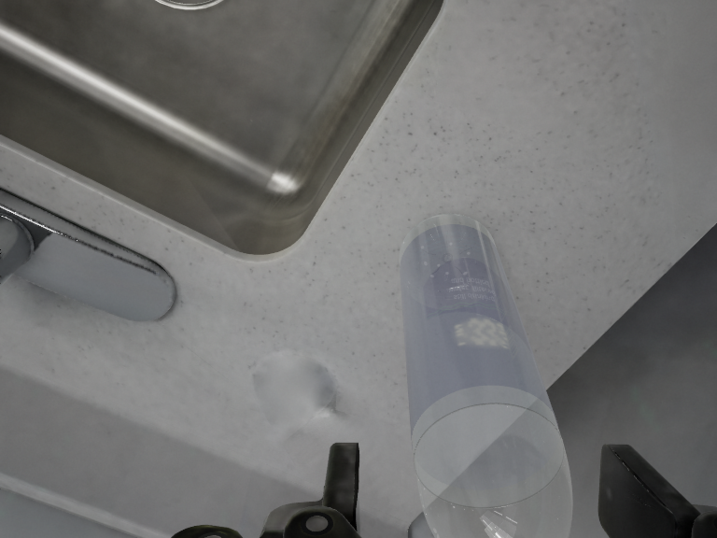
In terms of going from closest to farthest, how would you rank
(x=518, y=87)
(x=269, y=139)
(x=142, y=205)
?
(x=518, y=87) < (x=142, y=205) < (x=269, y=139)

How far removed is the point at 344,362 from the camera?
53.0cm

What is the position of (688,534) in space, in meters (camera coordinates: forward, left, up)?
(0.120, -0.064, -0.051)

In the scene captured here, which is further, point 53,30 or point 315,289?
point 53,30

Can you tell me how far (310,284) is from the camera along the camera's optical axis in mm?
490

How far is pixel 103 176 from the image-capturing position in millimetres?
491

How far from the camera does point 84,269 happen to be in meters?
0.468

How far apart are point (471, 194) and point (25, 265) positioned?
1.103ft

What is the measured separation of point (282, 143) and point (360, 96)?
0.091 metres

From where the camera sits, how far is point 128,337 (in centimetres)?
52.2

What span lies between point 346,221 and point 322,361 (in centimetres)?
13.5

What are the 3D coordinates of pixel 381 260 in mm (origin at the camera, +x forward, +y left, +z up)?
(477, -18, 7)

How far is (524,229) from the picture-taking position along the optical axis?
460 mm

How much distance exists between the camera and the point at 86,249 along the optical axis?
0.460m

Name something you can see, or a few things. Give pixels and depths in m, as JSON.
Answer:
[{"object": "clear bottle", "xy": [504, 446], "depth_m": 0.261}, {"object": "faucet base plate", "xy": [126, 283], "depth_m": 0.478}]

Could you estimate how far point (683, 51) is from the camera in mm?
392

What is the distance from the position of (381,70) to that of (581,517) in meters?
0.469

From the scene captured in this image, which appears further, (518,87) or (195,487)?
(195,487)
